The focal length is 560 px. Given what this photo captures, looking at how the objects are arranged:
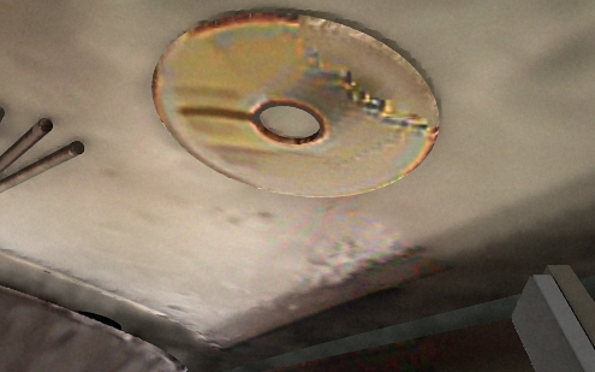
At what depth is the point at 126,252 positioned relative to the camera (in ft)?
0.796

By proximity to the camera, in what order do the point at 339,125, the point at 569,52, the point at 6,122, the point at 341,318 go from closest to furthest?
the point at 569,52
the point at 339,125
the point at 6,122
the point at 341,318

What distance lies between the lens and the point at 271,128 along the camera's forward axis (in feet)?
0.482

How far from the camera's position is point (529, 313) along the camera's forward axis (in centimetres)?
9.5

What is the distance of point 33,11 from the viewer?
0.122 m

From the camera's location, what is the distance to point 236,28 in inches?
4.51

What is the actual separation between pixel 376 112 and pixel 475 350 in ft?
0.235

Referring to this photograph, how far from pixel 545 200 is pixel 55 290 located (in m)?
0.267

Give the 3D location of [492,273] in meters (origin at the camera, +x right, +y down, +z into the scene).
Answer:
(0.066, 0.030, 0.200)

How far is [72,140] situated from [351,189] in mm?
86

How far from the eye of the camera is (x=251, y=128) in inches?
5.66

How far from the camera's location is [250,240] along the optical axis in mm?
209

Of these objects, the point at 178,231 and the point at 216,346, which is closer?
the point at 178,231

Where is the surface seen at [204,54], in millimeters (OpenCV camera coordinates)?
(-21, -29, 123)

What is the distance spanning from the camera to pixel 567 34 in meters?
0.108

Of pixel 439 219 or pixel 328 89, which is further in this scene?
pixel 439 219

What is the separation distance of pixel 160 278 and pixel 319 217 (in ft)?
0.372

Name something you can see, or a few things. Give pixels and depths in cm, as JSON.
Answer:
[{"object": "yellow small disc", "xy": [344, 98], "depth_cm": 12.8}]
